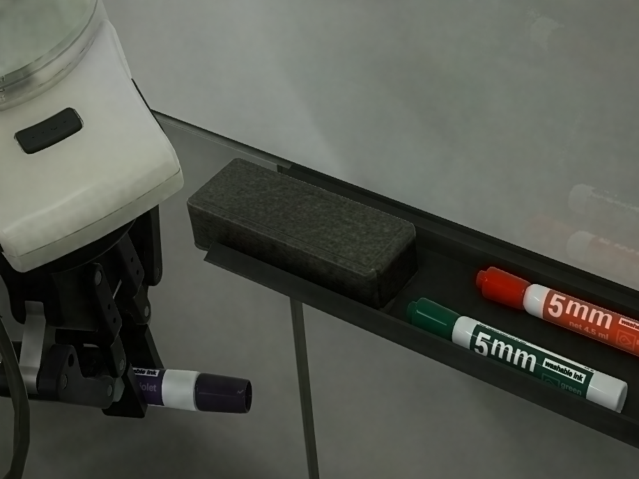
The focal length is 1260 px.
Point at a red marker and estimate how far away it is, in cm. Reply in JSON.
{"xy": [560, 304], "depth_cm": 64.5}
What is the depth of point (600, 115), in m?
0.595
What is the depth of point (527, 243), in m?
0.677
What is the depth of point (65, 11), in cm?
41.4
